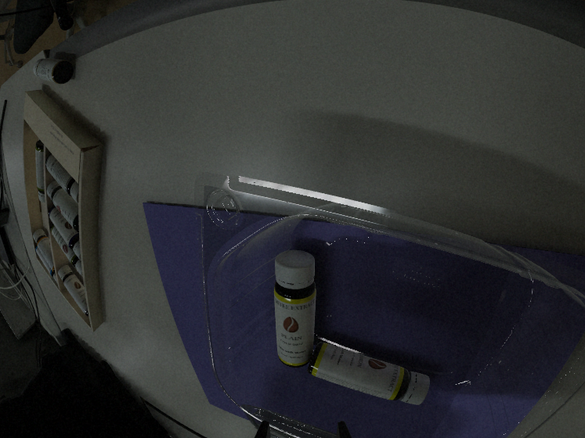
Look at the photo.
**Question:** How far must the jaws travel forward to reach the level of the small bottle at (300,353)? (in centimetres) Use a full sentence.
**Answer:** Only counting the approach direction, the small bottle at (300,353) is forward of the fingertip plane by 6.3 cm.

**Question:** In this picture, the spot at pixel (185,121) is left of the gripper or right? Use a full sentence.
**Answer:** Compared with the jaws, the spot at pixel (185,121) is off to the left.

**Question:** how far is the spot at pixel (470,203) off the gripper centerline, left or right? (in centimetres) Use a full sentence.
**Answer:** The left/right gap between the gripper fingers and the spot at pixel (470,203) measures 8.1 cm to the right.

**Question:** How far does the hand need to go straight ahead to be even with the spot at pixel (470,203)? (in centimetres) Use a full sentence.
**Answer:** Along the gripper's pointing direction, the spot at pixel (470,203) lies ahead of the fingertips by 3.4 cm.

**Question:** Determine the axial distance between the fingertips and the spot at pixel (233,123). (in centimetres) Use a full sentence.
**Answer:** To be level with the spot at pixel (233,123), the gripper must still advance 6.7 cm.

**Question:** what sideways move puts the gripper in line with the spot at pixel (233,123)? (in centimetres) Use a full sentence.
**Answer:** The left/right gap between the gripper fingers and the spot at pixel (233,123) measures 4.0 cm to the left.

